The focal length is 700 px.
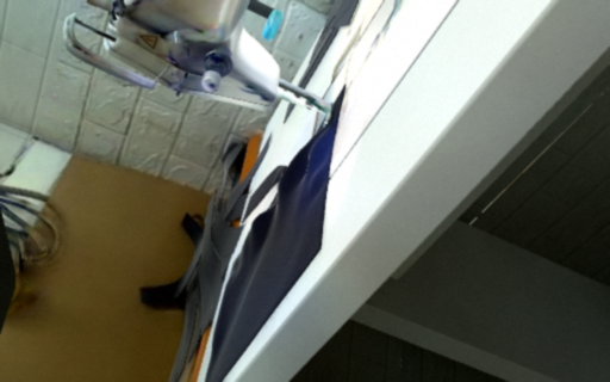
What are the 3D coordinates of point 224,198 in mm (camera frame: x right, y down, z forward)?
(-148, 14, 1279)

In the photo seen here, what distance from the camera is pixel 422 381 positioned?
1.246 m

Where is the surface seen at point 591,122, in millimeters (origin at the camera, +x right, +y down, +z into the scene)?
(424, -101, 1030)

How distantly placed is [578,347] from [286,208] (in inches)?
20.98

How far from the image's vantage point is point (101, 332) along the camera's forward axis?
1022mm

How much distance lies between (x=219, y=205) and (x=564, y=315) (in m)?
0.544

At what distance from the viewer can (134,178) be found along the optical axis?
4.020 feet

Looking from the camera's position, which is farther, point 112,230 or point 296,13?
point 112,230

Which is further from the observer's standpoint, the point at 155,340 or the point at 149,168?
the point at 149,168

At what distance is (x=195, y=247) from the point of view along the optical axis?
1140 millimetres

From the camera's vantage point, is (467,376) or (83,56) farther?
(467,376)

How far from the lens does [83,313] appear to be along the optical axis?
3.379 ft

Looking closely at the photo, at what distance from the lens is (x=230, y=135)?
1.161 meters

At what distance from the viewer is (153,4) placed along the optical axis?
54.9cm

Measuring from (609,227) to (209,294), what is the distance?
2.255 feet

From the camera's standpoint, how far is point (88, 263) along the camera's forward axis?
3.562 ft

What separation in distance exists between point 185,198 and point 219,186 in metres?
0.066
